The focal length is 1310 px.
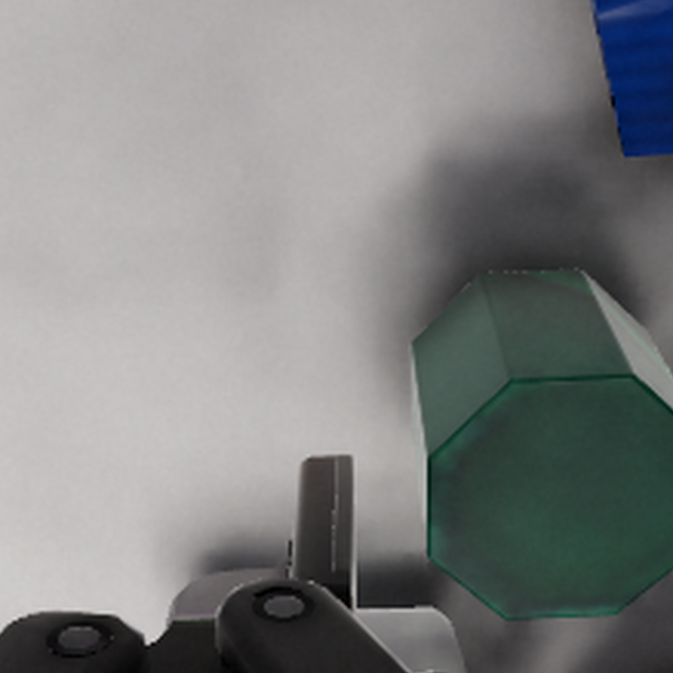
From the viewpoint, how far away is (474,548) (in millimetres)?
177

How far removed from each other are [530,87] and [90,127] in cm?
6.4

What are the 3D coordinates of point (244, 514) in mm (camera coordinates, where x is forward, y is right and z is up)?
(221, -16, -30)

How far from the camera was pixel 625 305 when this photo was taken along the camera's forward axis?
0.21 metres

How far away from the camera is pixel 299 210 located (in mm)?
200

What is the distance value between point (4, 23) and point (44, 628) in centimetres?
10.3

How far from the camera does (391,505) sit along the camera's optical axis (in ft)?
0.72

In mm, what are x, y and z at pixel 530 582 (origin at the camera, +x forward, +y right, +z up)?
(179, 27, -34)

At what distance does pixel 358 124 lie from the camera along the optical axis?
195 mm

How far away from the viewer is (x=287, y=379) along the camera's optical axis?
0.21 m

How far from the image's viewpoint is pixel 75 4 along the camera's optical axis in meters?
0.19

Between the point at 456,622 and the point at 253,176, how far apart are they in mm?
87

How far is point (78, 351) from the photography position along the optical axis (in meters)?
0.21
